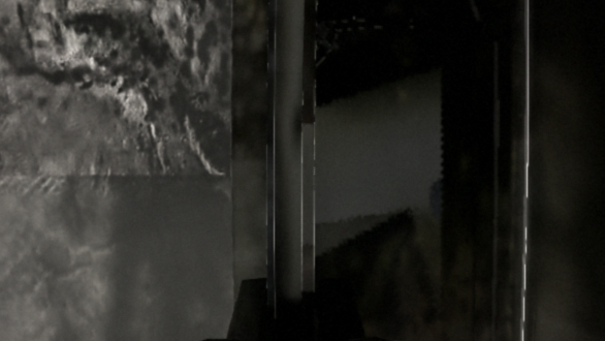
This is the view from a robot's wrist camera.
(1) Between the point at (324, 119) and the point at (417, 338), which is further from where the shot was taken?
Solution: The point at (417, 338).
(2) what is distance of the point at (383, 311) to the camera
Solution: About 0.206 m.
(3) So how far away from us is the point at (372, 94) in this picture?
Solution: About 0.196 m.
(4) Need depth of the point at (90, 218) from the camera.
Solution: About 0.299 m.
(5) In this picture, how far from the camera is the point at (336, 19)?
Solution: About 0.188 m.
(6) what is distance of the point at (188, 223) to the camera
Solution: About 0.322 m.
